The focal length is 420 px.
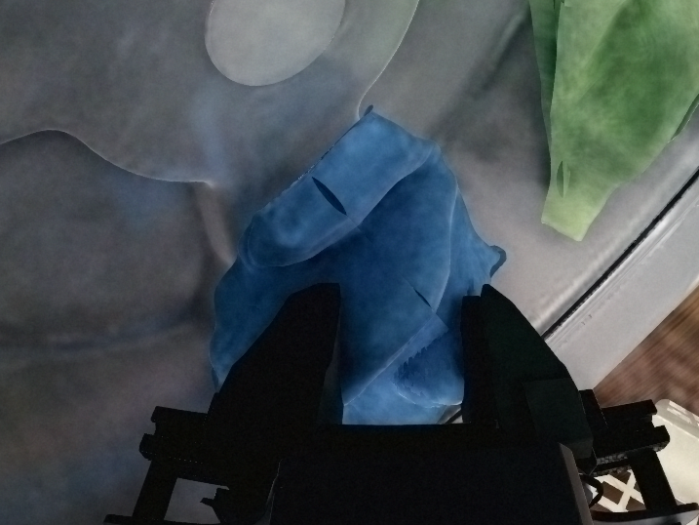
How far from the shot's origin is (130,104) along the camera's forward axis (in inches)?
2.19

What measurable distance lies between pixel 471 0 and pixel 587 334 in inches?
5.22

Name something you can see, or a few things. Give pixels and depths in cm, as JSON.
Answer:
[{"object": "green cloth", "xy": [611, 111], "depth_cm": 8.8}, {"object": "white plastic basket", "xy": [694, 458], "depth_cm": 19.1}]

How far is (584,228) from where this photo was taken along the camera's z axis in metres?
0.12

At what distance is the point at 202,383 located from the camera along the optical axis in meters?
0.13

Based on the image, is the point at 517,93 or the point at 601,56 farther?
the point at 517,93

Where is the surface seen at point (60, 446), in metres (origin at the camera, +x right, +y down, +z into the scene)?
(-0.077, 0.050, 0.088)

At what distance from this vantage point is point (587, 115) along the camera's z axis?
0.09m

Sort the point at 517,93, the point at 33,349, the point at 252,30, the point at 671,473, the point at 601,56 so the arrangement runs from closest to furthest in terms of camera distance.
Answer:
the point at 252,30 → the point at 601,56 → the point at 33,349 → the point at 517,93 → the point at 671,473

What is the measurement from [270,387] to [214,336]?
0.112 feet

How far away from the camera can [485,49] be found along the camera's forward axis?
135mm

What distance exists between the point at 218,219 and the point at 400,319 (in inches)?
2.03

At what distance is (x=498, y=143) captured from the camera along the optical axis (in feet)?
0.49

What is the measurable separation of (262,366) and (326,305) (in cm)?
2.3

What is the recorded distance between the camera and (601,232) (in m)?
0.13

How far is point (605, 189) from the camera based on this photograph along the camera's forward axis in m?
0.11

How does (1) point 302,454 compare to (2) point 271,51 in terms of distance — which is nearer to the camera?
(1) point 302,454

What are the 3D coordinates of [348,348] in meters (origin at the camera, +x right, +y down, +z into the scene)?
(0.000, 0.018, 0.088)
